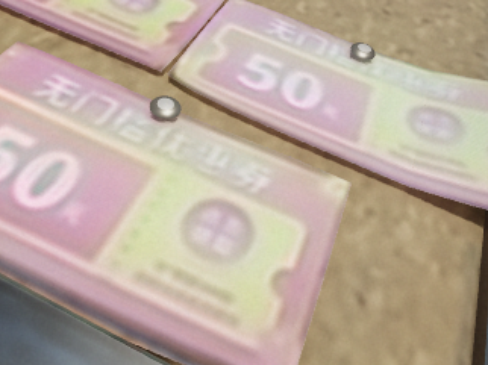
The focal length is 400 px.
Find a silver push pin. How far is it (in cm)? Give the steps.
Pixel: (159, 103)
Edges: (150, 106), (181, 106)
Apparent span = 181 − 150 = 31 px
True span ≈ 1.0 cm
Distance = focal length × true span / apparent span = 400 × 1.0 / 31 = 12.9 cm
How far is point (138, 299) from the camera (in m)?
0.101
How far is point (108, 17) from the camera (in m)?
0.158
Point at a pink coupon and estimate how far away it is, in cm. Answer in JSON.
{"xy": [344, 87], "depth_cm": 15.6}
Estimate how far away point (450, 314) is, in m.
0.113
